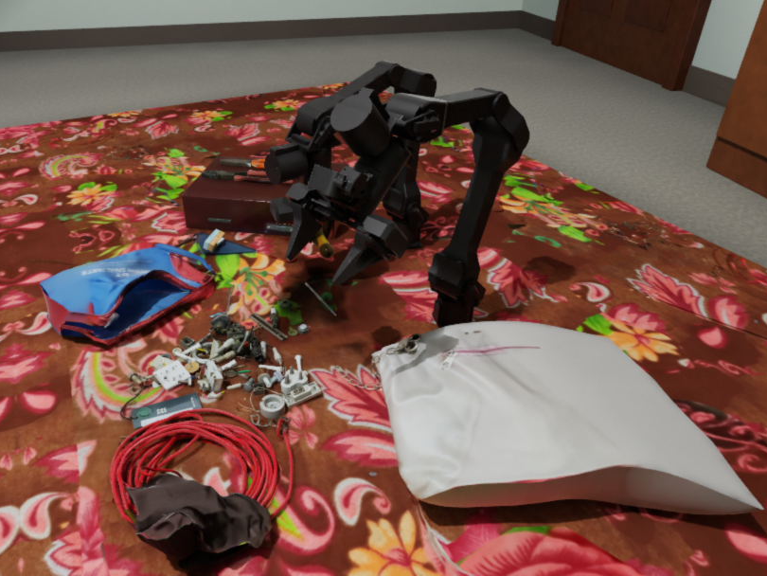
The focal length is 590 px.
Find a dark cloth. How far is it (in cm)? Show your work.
Location: (215, 532)
Opposite edges: (136, 510), (260, 545)
Size in pixels = √((260 - 136)² + (545 - 510)²) = 129 px
Actual size ≈ 15.6 cm
Distance from the camera = focal length · actual size / size in pixels = 590 · 15.6 / 129 = 71.3 cm
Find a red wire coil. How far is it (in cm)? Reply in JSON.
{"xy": [205, 429], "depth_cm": 89.1}
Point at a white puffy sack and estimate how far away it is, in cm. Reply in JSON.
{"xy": [450, 399], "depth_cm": 82.4}
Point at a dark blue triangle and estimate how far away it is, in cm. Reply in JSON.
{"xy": [232, 246], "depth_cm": 138.6}
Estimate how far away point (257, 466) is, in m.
0.826
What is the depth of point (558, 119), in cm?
220.3
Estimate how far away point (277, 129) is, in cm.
213.6
